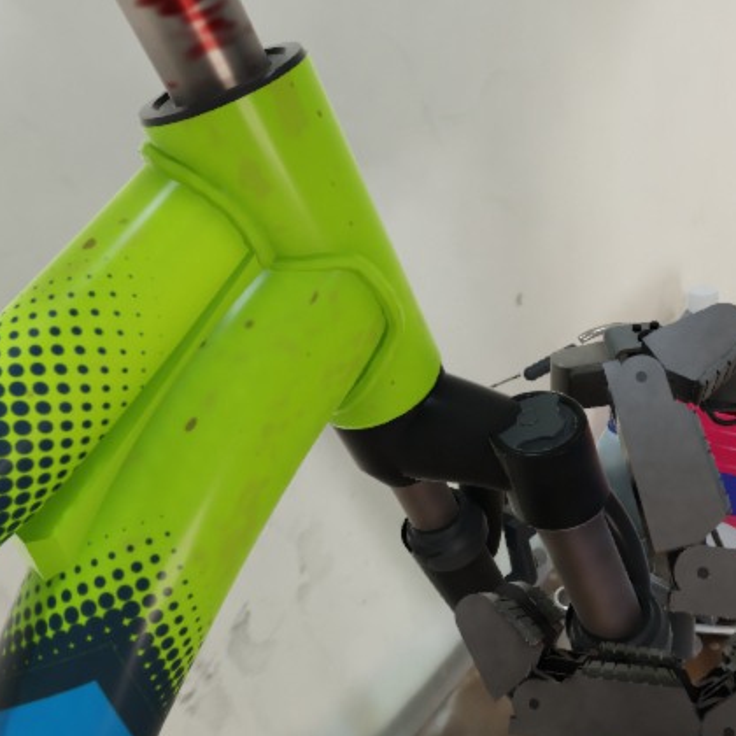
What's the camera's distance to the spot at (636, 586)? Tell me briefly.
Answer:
Approximately 30.3 cm.
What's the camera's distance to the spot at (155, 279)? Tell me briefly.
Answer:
Approximately 19.8 cm.
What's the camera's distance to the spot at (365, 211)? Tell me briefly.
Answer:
Approximately 22.0 cm.
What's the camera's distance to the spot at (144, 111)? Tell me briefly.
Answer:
Approximately 20.8 cm.
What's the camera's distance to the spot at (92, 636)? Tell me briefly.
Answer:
Approximately 19.4 cm.
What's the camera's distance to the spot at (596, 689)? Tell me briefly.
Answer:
Approximately 18.9 cm.
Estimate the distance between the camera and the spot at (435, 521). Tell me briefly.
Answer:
36.8 cm from the camera.
